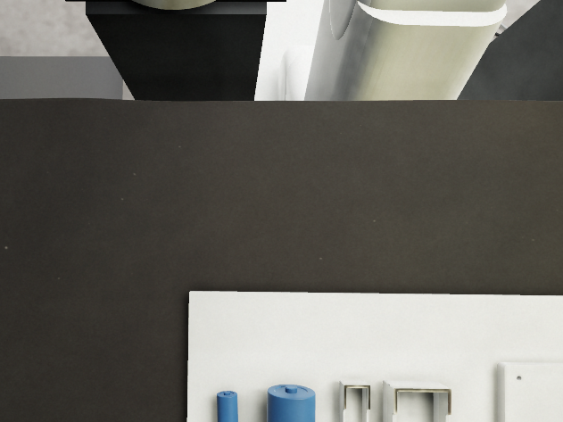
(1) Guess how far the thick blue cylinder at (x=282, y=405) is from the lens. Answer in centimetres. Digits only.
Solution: 25.9
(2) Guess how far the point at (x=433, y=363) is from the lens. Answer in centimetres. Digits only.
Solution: 30.6
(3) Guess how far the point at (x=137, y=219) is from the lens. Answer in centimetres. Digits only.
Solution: 29.9
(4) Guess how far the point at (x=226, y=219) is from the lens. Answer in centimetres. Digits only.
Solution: 30.7
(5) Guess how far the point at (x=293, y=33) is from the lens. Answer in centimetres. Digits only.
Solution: 99.1
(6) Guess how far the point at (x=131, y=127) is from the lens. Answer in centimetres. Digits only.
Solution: 30.7
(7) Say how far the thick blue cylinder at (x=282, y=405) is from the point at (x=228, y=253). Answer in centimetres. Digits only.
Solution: 11.2
